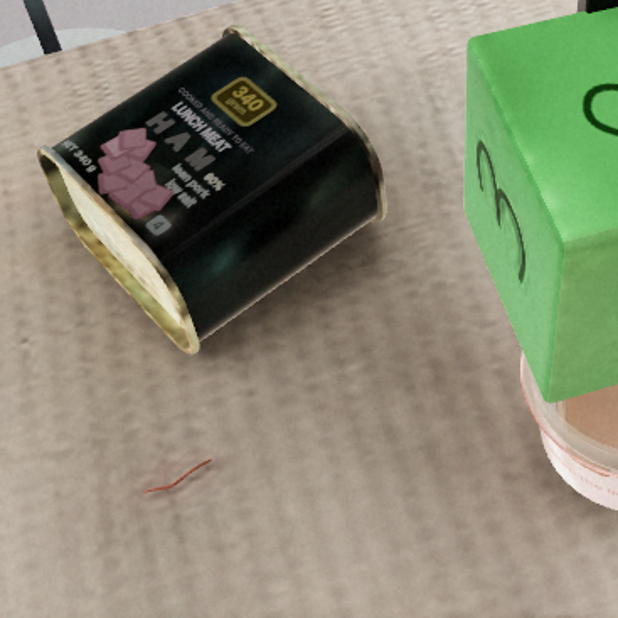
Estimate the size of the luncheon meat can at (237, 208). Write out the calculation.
Actual span ≈ 9.2 cm
Edge pixels: (149, 84), (288, 279)
Span in the image = √((288 - 149)² + (279 - 84)²) = 239 px
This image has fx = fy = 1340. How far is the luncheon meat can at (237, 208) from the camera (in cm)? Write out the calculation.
Depth = focal length × actual span / span in the image = 1340 × 9.2 / 239 = 51.6 cm
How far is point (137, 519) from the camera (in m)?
0.46
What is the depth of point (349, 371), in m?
0.49
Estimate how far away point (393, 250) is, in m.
0.53
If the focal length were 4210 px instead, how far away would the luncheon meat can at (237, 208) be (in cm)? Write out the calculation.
Depth = focal length × actual span / span in the image = 4210 × 9.2 / 239 = 162.1 cm
